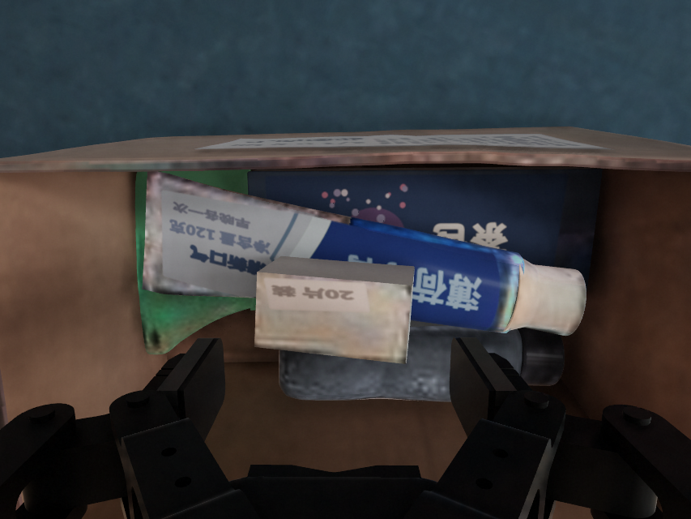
(1) Does the point at 144,178 fall at a range of less than 18 cm from the camera? Answer yes or no.
Solution: No.
(2) Can you measure the point at 615,289 to the small white box at 319,314?
Solution: 13.9 cm.
(3) Guess how far the small white box at 319,314 is from the lens.
Solution: 18.5 cm.
(4) whats closer to the camera the point at 244,405 or the point at 58,360
Solution: The point at 58,360.
(5) I need to know: is the point at 210,216 nearer the camera than the point at 521,481 is? Answer yes or no.
Solution: No.
(6) how far away is the point at 592,178 from the camera in this shot
Solution: 22.6 cm.
(7) I'd like to know the distance between the point at 592,178 and the point at 210,216.
Solution: 18.1 cm.
(8) In three-dimensional space, how far apart are the point at 521,481 and the point at 244,405?
Solution: 19.7 cm.
